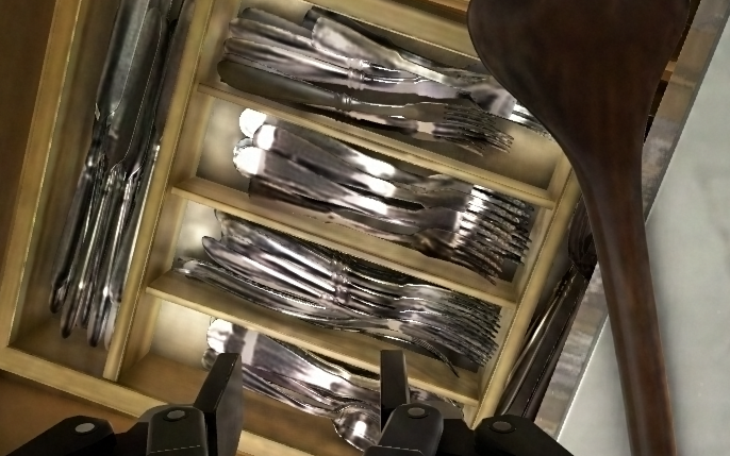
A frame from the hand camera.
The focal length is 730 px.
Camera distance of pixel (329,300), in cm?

It's roughly 45.7 centimeters from the lens.

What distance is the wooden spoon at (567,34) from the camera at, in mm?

Estimated at 258 millimeters.

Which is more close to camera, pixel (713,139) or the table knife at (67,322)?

pixel (713,139)

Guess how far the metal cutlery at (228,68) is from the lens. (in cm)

It's about 45.0 centimeters away.

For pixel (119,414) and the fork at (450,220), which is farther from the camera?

I'd go with pixel (119,414).

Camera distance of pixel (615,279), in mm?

267 millimeters from the camera.

